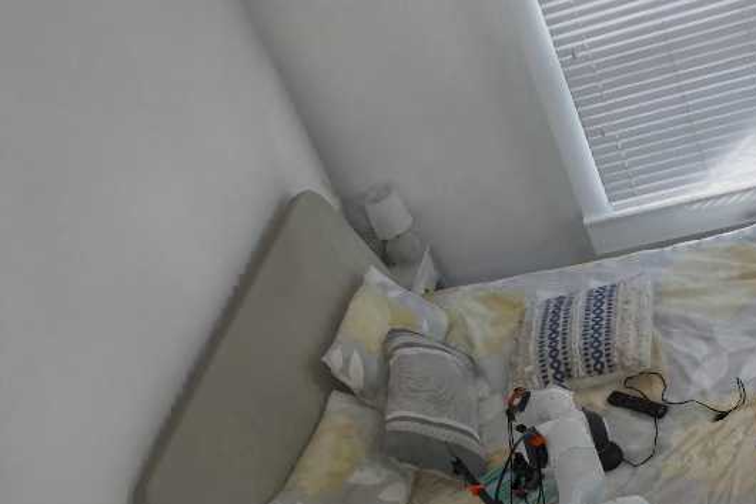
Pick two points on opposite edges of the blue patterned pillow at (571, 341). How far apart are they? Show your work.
True size ~ 47.3 cm
Edge pixels: (512, 356), (651, 323)
Apparent size = sqrt((651 - 512)**2 + (356 - 323)**2) = 143 px
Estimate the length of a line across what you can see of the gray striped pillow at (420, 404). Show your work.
True size ~ 30.3 cm
Edge pixels: (385, 403), (477, 407)
Apparent size = sqrt((477 - 385)**2 + (407 - 403)**2) = 92 px
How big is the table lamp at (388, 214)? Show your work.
True size ~ 33.3 cm
Edge pixels: (375, 188), (411, 261)
Apparent size = sqrt((411 - 375)**2 + (261 - 188)**2) = 81 px
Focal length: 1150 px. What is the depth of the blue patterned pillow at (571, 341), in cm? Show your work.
Distance from the camera = focal length * true size / apparent size = 1150 * 47.3 / 143 = 380.4 cm
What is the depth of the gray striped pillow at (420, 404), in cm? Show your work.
Distance from the camera = focal length * true size / apparent size = 1150 * 30.3 / 92 = 378.8 cm
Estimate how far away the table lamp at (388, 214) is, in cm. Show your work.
Distance from the camera = focal length * true size / apparent size = 1150 * 33.3 / 81 = 472.8 cm
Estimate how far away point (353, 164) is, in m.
4.728
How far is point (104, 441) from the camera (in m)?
3.008
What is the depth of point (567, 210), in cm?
470.6
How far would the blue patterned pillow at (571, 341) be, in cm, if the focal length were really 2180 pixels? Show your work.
Distance from the camera = focal length * true size / apparent size = 2180 * 47.3 / 143 = 721.1 cm
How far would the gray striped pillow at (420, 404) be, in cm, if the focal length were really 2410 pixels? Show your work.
Distance from the camera = focal length * true size / apparent size = 2410 * 30.3 / 92 = 793.7 cm
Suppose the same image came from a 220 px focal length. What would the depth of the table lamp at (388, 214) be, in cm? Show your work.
Distance from the camera = focal length * true size / apparent size = 220 * 33.3 / 81 = 90.4 cm
